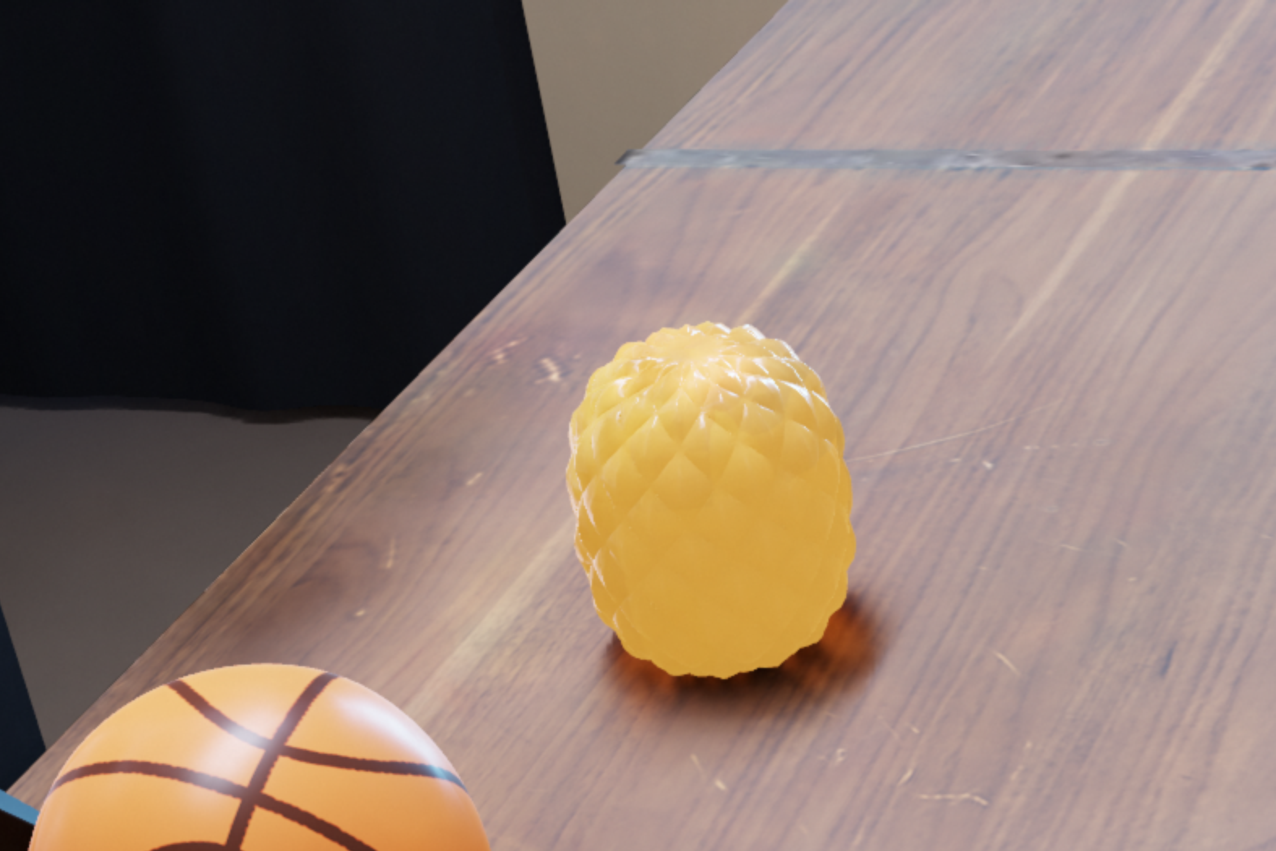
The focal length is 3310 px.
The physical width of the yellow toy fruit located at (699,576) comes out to 8.2 cm.
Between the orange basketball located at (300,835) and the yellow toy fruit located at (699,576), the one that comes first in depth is the orange basketball.
